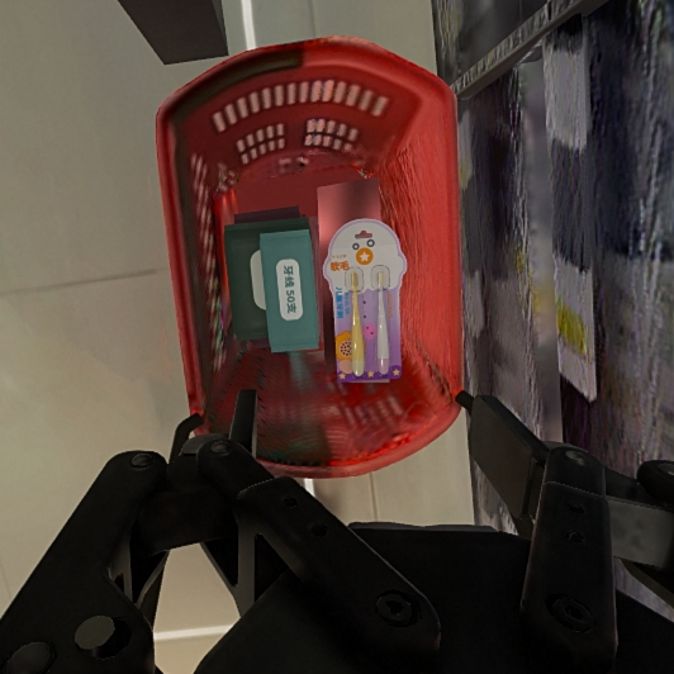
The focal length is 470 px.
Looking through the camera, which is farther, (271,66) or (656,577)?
(271,66)

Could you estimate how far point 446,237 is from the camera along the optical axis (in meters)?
0.52

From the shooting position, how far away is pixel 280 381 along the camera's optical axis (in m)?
0.75

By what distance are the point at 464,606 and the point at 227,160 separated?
2.271 ft

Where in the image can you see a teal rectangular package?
(293,255)

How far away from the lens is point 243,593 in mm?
99

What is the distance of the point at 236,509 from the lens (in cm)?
9.6

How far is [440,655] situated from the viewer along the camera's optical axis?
0.235 ft

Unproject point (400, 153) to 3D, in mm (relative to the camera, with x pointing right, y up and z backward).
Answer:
(83, 249, -635)

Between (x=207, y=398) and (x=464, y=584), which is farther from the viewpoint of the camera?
(x=207, y=398)

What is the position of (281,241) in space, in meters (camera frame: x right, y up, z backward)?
(-0.078, 0.133, -0.634)

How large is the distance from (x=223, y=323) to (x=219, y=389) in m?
0.10

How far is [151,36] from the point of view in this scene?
2.085ft

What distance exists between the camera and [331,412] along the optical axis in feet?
2.23

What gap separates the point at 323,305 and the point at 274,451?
0.754ft

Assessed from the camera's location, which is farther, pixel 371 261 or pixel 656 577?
pixel 371 261

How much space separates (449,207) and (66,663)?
515 mm

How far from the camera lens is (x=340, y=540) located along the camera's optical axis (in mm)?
82
